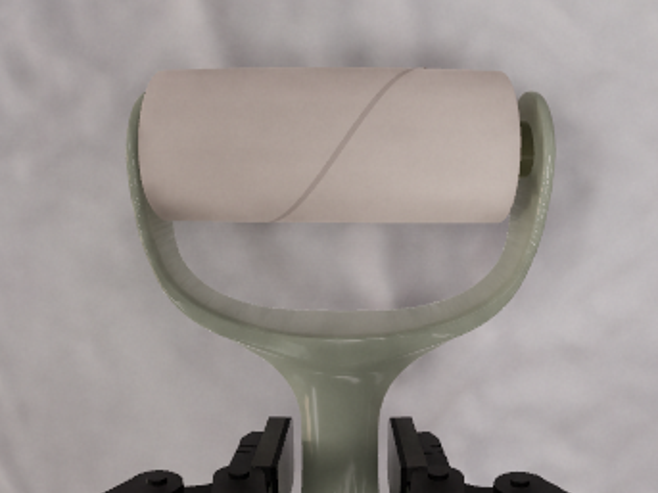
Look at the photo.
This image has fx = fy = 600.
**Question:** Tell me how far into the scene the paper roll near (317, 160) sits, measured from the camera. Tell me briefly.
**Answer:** Estimated at 14.8 centimetres.

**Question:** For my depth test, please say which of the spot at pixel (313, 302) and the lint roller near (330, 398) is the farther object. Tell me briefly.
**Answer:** My answer is the spot at pixel (313, 302).

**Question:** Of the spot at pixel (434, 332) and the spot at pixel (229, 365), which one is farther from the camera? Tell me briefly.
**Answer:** The spot at pixel (229, 365).

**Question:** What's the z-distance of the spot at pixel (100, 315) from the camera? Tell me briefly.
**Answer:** That's 20.6 centimetres.

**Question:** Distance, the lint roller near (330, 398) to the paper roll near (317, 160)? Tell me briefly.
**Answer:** About 6.1 centimetres.

